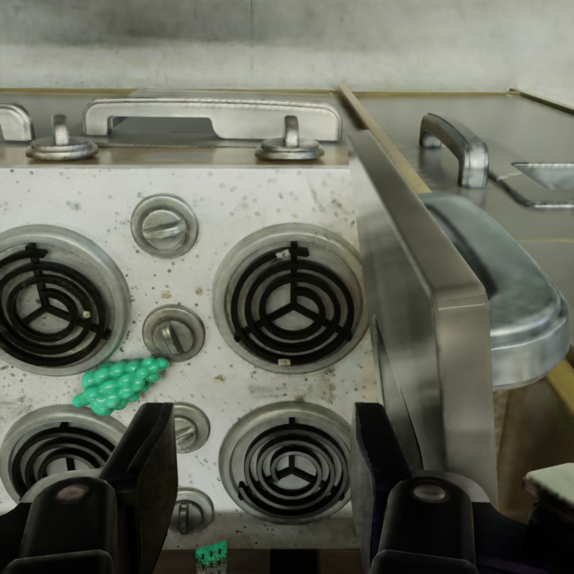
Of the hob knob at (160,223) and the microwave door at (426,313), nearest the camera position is the microwave door.
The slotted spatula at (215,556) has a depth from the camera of 0.565 m.
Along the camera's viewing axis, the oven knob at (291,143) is 0.529 m out.
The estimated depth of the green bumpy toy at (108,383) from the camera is 0.541 m.
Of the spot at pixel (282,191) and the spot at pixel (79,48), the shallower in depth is the spot at pixel (282,191).
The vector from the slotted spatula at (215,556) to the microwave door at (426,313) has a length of 0.511 m.
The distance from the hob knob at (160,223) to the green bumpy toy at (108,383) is 0.141 m.
